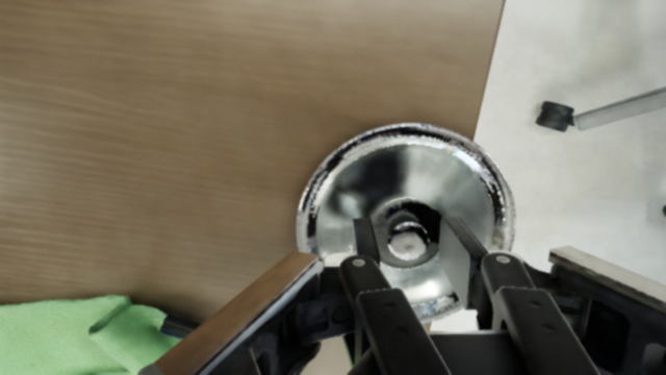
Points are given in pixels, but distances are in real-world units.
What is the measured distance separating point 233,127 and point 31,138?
8.8cm

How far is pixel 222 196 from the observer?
0.177 meters

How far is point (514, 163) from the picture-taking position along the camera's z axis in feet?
2.915

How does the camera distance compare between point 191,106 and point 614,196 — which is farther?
point 614,196

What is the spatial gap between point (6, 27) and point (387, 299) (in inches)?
7.07

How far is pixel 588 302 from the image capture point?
11.5 cm

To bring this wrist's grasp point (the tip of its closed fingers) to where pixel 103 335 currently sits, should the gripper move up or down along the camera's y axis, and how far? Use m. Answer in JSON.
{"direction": "down", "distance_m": 0.043}

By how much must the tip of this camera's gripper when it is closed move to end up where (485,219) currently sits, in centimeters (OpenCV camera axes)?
(3.8, -0.7, 0.8)

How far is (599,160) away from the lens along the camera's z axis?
88.4 centimetres

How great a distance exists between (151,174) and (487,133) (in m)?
0.821

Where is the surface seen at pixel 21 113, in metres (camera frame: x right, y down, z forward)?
(-0.132, -0.031, 0.167)

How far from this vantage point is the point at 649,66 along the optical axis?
2.709 ft

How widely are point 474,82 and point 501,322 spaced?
0.099 m

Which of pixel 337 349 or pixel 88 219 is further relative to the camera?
pixel 337 349

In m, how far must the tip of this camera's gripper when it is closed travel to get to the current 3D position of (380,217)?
0.014

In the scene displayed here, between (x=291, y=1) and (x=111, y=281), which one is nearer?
(x=291, y=1)

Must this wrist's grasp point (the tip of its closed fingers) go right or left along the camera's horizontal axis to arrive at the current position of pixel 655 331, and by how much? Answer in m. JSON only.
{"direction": "right", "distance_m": 0.047}

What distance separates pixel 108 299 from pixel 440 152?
0.171 metres

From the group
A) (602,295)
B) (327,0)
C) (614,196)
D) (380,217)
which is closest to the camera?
(602,295)

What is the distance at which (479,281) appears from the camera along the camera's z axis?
129mm

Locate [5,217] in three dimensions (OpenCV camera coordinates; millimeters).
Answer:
(-150, 14, 182)

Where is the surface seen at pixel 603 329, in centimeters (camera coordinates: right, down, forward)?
(7.9, 4.1, 11.5)

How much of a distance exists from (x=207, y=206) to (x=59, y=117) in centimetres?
7.1

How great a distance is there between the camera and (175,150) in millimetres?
171

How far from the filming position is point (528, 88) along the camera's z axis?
0.842m

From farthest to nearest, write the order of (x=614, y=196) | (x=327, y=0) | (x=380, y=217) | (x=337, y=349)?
(x=614, y=196) > (x=337, y=349) > (x=380, y=217) > (x=327, y=0)

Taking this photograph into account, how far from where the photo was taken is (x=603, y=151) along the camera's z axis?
0.878 m
